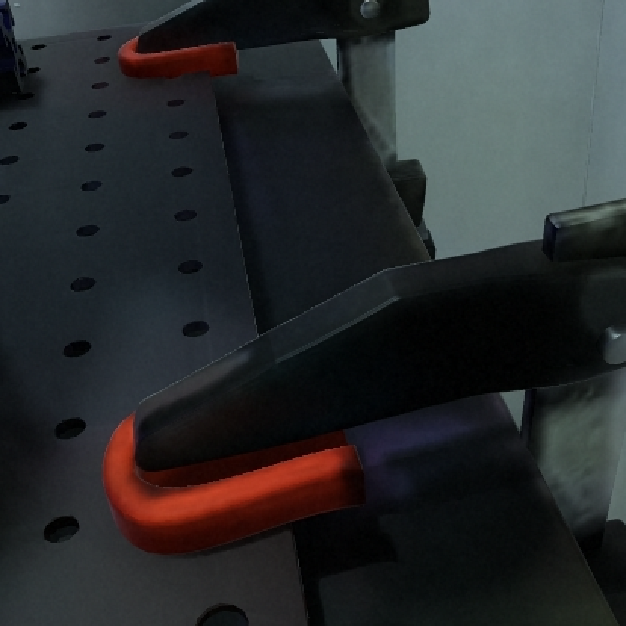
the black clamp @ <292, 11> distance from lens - 12.4 inches.
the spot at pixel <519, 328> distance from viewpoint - 5.7 inches.
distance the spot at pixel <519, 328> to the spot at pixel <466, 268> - 0.5 inches.
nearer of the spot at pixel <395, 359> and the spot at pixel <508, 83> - The spot at pixel <395, 359>.
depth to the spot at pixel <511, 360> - 5.9 inches.
